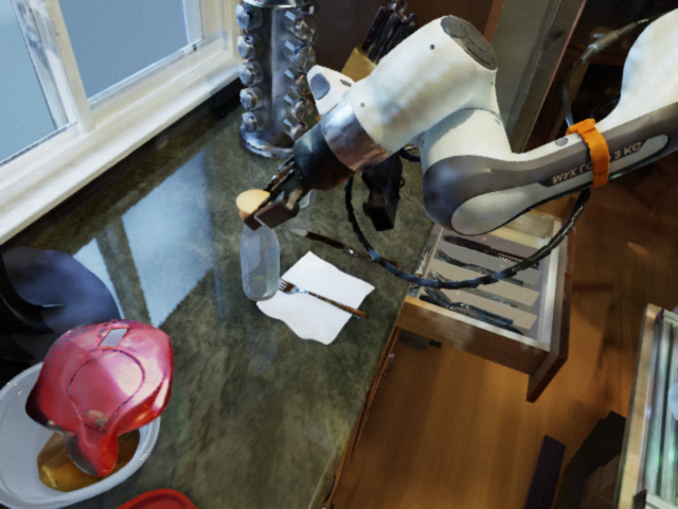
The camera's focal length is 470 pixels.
The clear bottle at (x=255, y=248) — depth? No need to be exact. Tell me briefly.
It's about 67 cm away.

The white napkin at (x=307, y=319) — depth? No need to be exact. Tell me briefly.
It's about 78 cm away.

The open utensil drawer at (x=547, y=347) — depth? No need to be exact. Tell me briefly.
It's about 89 cm away.

The knives at (x=316, y=238) — depth? No need to be exact. Tell me briefly.
It's about 92 cm away.

The spice jar at (x=252, y=46) — depth? No need to be exact. Tell me briefly.
It's about 94 cm away.

The large red lid at (x=134, y=364) — depth? No need to be exact. Tell me briefly.
It's about 59 cm away.

I want to know how far the clear bottle at (x=255, y=248) is from the point at (x=52, y=381). No need to be exact. Tell me briefly.
Looks like 29 cm.

which one closer to camera, the point at (x=393, y=0) or the point at (x=455, y=124)? Tell me briefly.
the point at (x=455, y=124)

